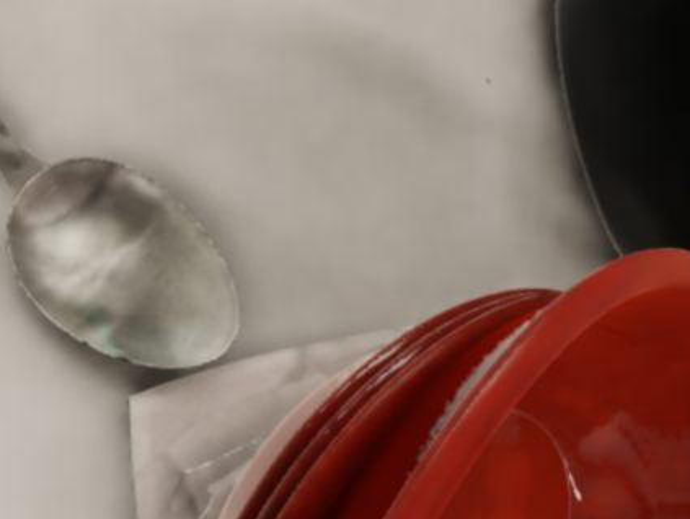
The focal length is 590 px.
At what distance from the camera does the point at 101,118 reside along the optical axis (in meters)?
0.138

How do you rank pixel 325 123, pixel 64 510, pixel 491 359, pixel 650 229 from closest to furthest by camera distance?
pixel 491 359 < pixel 64 510 < pixel 325 123 < pixel 650 229

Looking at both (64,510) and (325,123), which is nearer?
(64,510)

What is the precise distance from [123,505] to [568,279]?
182mm

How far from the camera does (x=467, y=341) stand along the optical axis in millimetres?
97

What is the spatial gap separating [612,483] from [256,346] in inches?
4.50

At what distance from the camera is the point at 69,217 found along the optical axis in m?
0.132

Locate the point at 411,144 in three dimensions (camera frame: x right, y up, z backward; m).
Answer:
(0.021, 0.037, -0.187)

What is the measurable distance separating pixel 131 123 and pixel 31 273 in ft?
0.150

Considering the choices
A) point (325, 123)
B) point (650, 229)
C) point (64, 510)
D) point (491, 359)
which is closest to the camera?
point (491, 359)

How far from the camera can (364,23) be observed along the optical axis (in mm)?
180

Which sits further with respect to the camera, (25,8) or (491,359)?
(25,8)

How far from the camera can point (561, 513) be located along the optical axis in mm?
156

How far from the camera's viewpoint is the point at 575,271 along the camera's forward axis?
22.8 cm

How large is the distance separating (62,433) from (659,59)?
0.709 feet

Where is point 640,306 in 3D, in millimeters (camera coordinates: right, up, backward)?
(60, -7, -109)

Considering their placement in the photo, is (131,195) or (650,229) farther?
(650,229)

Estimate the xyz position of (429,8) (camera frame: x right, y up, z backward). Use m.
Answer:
(0.030, 0.089, -0.195)

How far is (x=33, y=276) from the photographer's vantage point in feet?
0.404

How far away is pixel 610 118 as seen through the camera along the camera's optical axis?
0.203m

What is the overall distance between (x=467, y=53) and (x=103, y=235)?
0.141 metres

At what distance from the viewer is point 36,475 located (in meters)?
0.123

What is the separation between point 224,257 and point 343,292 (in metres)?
0.038
